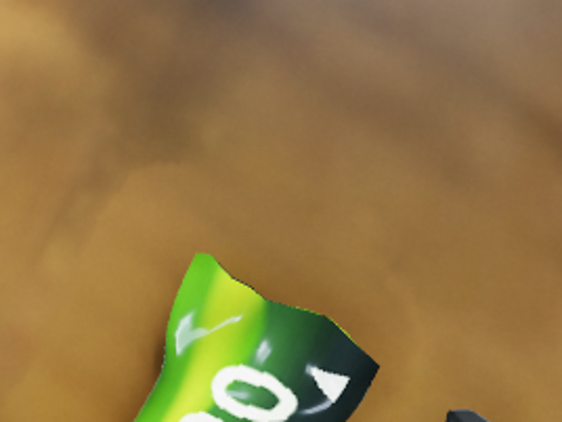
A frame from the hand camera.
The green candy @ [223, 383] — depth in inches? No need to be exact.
3
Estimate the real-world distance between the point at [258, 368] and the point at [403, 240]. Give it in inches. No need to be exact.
1
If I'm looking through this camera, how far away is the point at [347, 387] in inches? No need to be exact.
3
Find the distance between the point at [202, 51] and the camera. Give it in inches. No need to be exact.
4
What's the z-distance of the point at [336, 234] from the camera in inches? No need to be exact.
4
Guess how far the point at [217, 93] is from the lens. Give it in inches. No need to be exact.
4
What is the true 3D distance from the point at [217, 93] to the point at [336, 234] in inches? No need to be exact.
1
